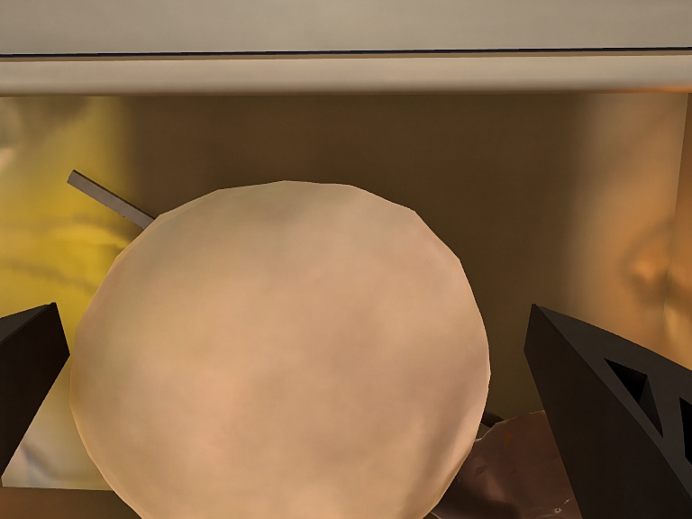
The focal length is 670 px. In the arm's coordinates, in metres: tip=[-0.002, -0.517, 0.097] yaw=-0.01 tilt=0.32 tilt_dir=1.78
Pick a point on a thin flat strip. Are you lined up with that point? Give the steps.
Thin flat strip: at (86, 186)
Spot straight below the gripper: (315, 303)
Gap right in the image ≈ -0.050 m
Gap up in the image ≈ 0.025 m
Image right, in the arm's axes = (cos(yaw), sin(yaw)) = (cos(-0.01), sin(-0.01)) = (1.000, -0.010)
Image up, in the arm's axes = (-sin(yaw), cos(yaw)) = (0.010, 1.000)
Move = gap right × image right + gap up × image up = -0.050 × (1.000, -0.010) + 0.025 × (0.010, 1.000) = (-0.050, 0.026) m
Goal = tip + move = (-0.002, -0.517) + (-0.050, 0.026) = (-0.052, -0.491) m
Distance to move = √((-0.050)² + 0.026²) = 0.056 m
Lined up (within 0.02 m)? 0.056 ≥ 0.02, so no
